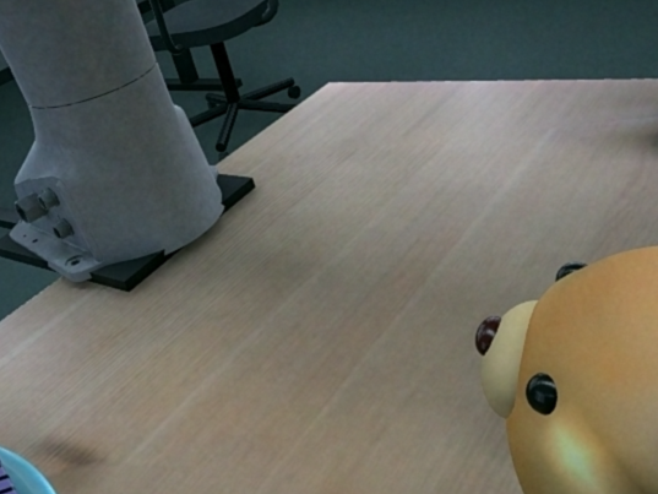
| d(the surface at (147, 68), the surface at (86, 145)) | 3.1 inches |
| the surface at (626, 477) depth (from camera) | 5.8 inches |
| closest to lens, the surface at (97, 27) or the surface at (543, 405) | the surface at (543, 405) |
